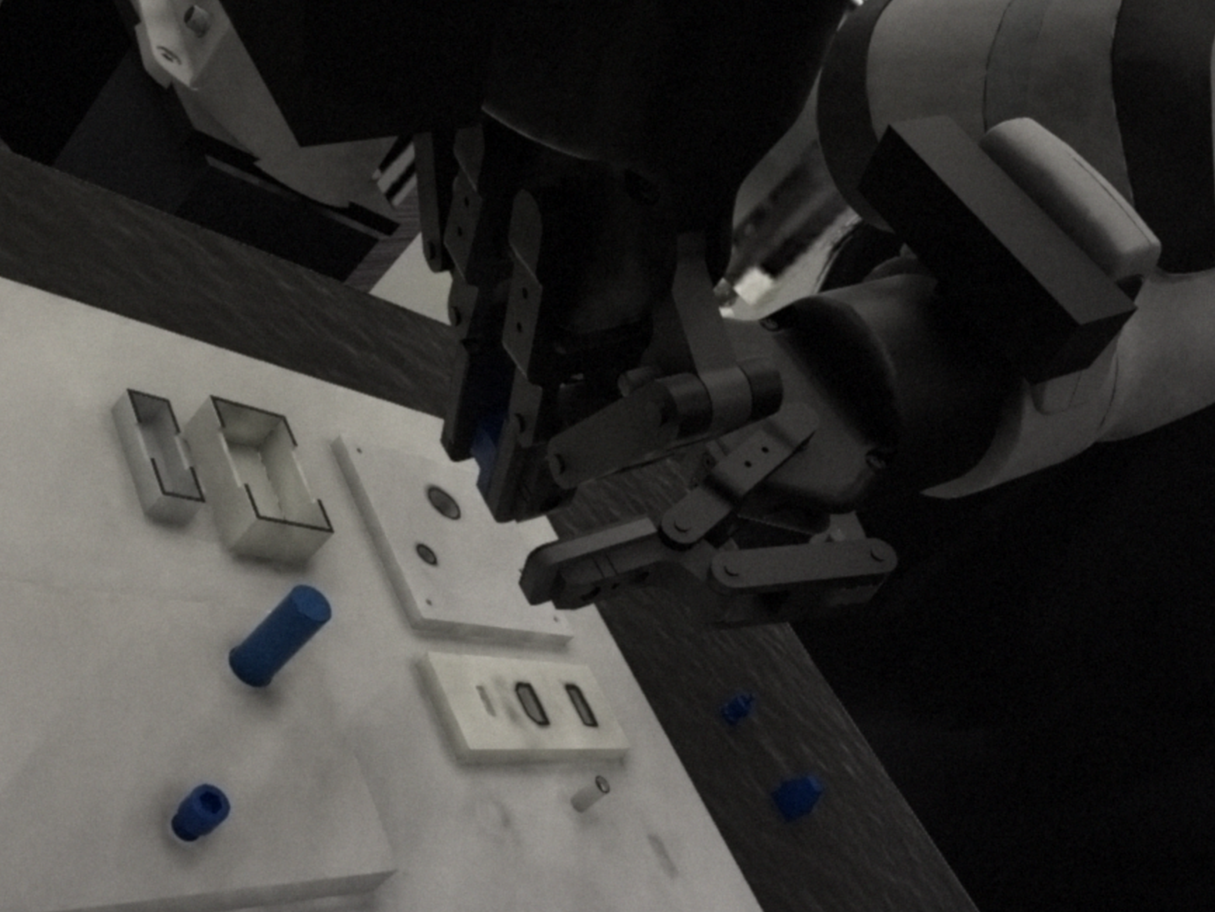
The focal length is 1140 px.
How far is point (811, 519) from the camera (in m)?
0.358
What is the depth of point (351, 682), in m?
0.437
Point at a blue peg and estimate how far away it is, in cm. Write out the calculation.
Position in the image: (295, 623)
Edge pixels: (237, 678), (321, 594)
Size in the image = sqrt((321 - 237)**2 + (678 - 594)**2) = 119 px
True size ~ 4.0 cm
Distance from the camera = focal length * true size / size in the image = 1140 * 4.0 / 119 = 38.3 cm
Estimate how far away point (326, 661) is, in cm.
43.4
